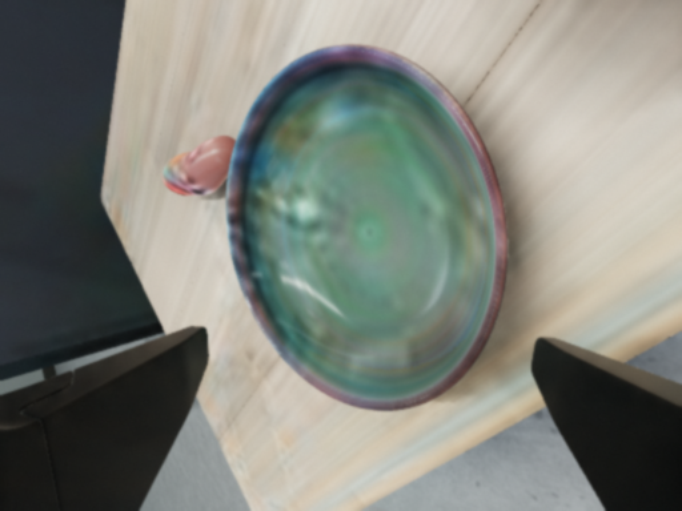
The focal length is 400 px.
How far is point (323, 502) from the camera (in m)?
0.368
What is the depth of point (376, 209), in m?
0.258
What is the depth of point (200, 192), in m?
0.383
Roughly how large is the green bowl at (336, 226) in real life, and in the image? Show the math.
Physical size: about 20.1 cm
Edges: (322, 48), (412, 406)
Apparent size = sqrt((412 - 322)^2 + (406 - 48)^2) = 369 px
